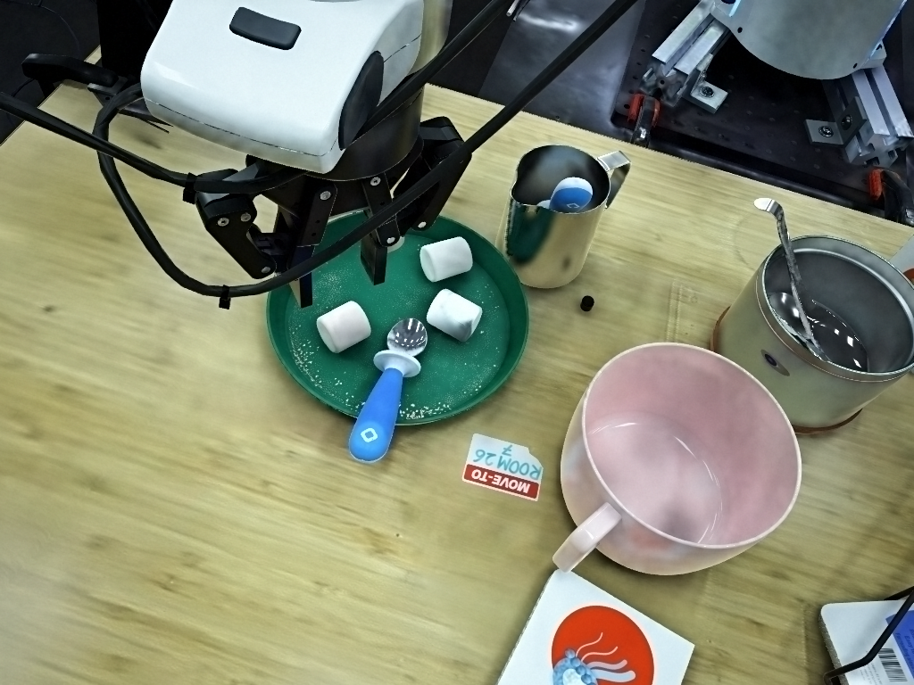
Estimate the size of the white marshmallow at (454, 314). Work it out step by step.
Real size ≈ 3.8 cm
Edges: (432, 302), (476, 327)
Size in the image = sqrt((476 - 432)^2 + (327 - 302)^2) = 51 px
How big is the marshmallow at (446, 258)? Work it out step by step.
Real size ≈ 3.9 cm
Edges: (421, 265), (471, 252)
Size in the image = sqrt((471 - 421)^2 + (265 - 252)^2) = 52 px
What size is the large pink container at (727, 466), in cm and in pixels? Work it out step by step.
Real size ≈ 13.4 cm
Edges: (561, 455), (801, 462)
Size in the image = sqrt((801 - 561)^2 + (462 - 455)^2) = 240 px
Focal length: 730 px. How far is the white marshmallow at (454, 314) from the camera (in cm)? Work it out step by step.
Distance from the camera = focal length * real size / size in the image = 730 * 3.8 / 51 = 54.4 cm
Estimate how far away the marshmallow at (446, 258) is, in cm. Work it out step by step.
Distance from the camera = focal length * real size / size in the image = 730 * 3.9 / 52 = 54.8 cm
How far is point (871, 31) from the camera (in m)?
0.712
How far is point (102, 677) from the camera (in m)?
0.390
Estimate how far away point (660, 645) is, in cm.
41.9
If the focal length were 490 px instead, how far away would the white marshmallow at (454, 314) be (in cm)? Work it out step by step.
Distance from the camera = focal length * real size / size in the image = 490 * 3.8 / 51 = 36.5 cm
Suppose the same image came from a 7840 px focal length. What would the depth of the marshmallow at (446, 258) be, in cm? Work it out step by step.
Distance from the camera = focal length * real size / size in the image = 7840 * 3.9 / 52 = 588.0 cm
